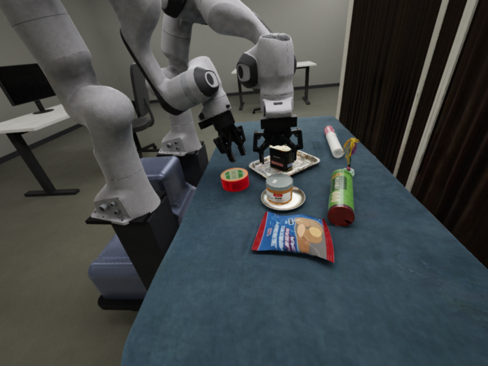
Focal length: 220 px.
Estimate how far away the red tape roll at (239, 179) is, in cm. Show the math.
Real size: about 9.8 cm
Opposite edges: (221, 181), (248, 177)
Apparent size = sqrt((248 - 221)^2 + (181 - 177)^2) = 27 px
Distance from the camera = focal length * real size / apparent size = 220 * 9.8 / 27 = 79.9 cm
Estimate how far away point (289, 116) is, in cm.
54.5
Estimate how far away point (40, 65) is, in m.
0.493
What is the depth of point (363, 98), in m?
1.504
